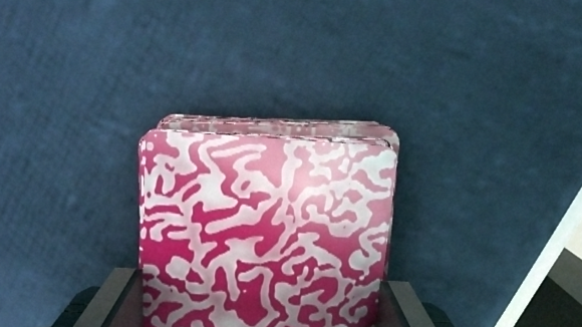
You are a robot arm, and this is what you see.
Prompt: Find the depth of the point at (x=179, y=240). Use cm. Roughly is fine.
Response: 15

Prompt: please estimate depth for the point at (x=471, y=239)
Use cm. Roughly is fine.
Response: 17

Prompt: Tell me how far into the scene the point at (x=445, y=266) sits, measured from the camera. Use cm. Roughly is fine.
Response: 17

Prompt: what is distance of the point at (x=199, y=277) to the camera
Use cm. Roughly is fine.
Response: 15

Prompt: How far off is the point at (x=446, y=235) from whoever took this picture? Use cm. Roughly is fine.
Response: 17

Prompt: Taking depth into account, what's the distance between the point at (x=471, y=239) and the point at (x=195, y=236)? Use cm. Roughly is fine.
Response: 8

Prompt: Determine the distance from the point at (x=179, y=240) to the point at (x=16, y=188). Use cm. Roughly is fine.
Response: 5

